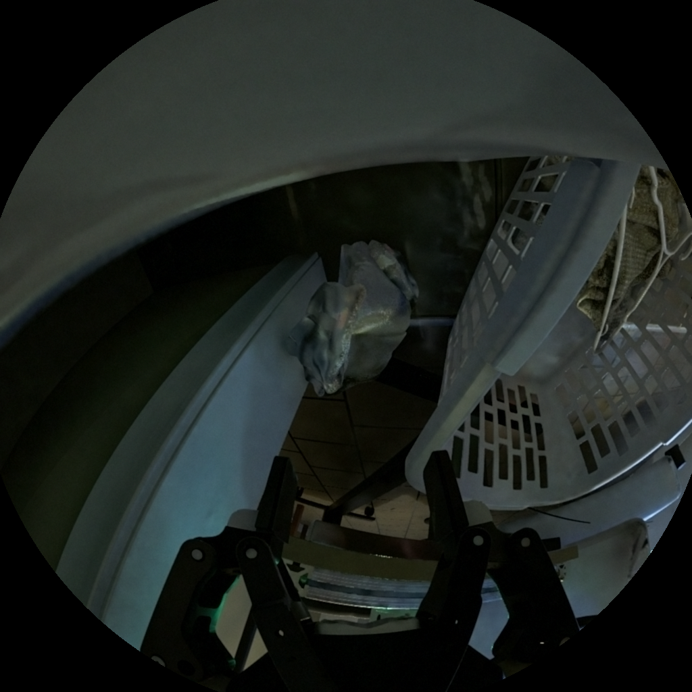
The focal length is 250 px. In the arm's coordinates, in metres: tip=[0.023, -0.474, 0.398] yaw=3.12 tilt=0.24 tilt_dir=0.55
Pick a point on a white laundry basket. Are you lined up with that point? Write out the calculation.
White laundry basket: at (531, 338)
Spot straight below the gripper: (394, 243)
Gap right in the image: about 0.086 m
Gap up in the image: about 0.037 m (measured parallel to the ground, though from here the point appears below the landing spot)
Image right, in the arm's axes = (cos(yaw), sin(yaw)) = (cos(3.12), sin(3.12)) = (-1.000, 0.022)
Image up, in the arm's axes = (-sin(yaw), cos(yaw)) = (-0.022, -1.000)
Move = gap right * image right + gap up * image up = 0.086 * (-1.000, 0.022) + 0.037 * (-0.022, -1.000) = (-0.087, -0.035) m
Target = tip + move = (0.023, -0.474) + (-0.087, -0.035) = (-0.064, -0.509) m
Length of the move = sqrt((-0.087)^2 + (-0.035)^2) = 0.094 m
Lined up (within 0.02 m)? 0.094 >= 0.02, so no
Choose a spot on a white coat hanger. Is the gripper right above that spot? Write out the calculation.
White coat hanger: at (597, 338)
Spot straight below the gripper: (394, 243)
Gap right in the image: about 0.363 m
Gap up in the image: about -0.057 m
Image right, in the arm's axes = (cos(yaw), sin(yaw)) = (cos(3.12), sin(3.12)) = (-1.000, 0.022)
Image up, in the arm's axes = (-sin(yaw), cos(yaw)) = (-0.022, -1.000)
Move = gap right * image right + gap up * image up = 0.363 * (-1.000, 0.022) + (-0.057) * (-0.022, -1.000) = (-0.362, 0.065) m
Target = tip + move = (0.023, -0.474) + (-0.362, 0.065) = (-0.339, -0.409) m
Length of the move = sqrt((-0.362)^2 + 0.065^2) = 0.368 m
Lined up (within 0.02 m)? 0.368 >= 0.02, so no
